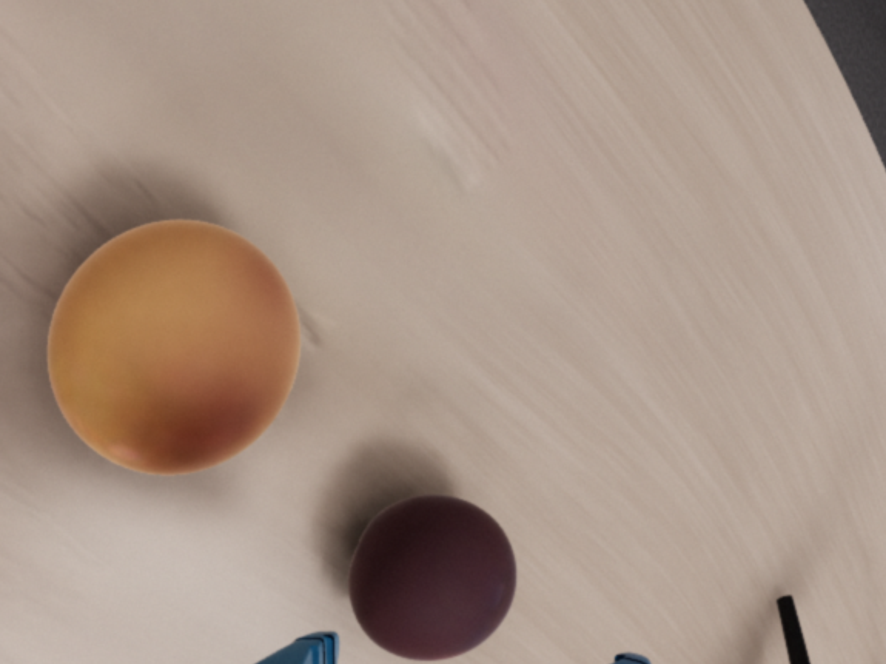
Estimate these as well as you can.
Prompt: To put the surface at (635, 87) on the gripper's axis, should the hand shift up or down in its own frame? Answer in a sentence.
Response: You'd move up.

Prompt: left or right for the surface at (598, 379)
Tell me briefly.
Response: The surface at (598, 379)? right.

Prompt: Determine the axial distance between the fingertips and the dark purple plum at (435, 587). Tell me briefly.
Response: Close to 2.3 cm.

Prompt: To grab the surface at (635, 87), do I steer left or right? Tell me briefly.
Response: The surface at (635, 87)? right.

